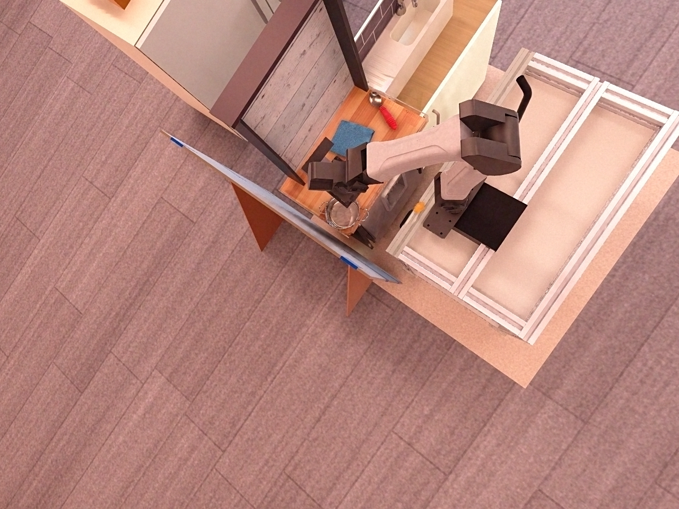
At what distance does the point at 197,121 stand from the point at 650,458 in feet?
7.448

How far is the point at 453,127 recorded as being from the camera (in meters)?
0.587

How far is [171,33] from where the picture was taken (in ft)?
3.744

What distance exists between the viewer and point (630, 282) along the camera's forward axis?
4.301 ft

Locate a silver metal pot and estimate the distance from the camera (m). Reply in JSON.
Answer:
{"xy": [337, 220], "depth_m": 1.062}

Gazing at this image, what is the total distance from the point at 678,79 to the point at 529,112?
82.0cm

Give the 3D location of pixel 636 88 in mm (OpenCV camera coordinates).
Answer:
(1099, -614, 1384)

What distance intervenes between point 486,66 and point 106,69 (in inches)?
77.04

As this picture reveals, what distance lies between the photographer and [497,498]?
1329mm

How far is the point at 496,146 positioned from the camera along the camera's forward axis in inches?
22.77

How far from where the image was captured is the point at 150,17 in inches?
42.89

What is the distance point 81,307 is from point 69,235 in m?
0.394

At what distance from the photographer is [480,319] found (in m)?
1.416

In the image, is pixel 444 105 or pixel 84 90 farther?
pixel 84 90

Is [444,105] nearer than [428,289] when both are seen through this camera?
Yes

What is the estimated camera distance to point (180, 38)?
1.174 meters

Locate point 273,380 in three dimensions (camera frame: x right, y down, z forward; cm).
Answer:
(-28.1, 53.5, 158.8)

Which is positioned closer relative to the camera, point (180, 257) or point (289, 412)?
point (289, 412)
